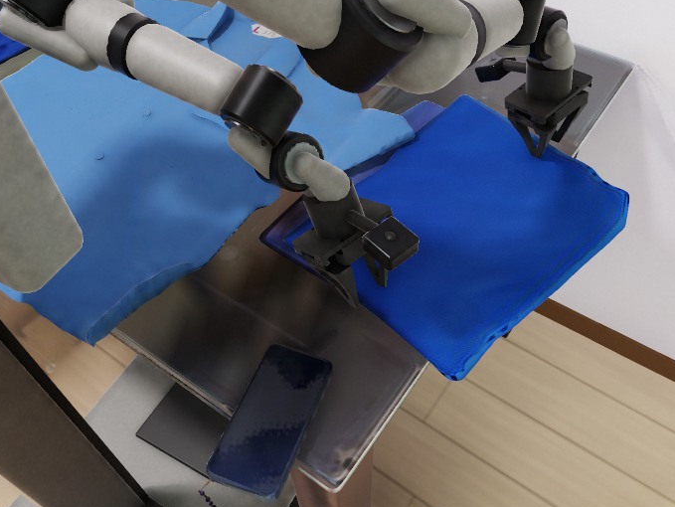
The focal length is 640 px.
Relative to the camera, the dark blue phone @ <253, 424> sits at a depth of 69 cm.
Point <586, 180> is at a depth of 87 cm.
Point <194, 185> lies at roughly 93 cm from the camera.
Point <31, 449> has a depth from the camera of 80 cm.
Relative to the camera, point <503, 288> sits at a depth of 77 cm.
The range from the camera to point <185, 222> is 88 cm.
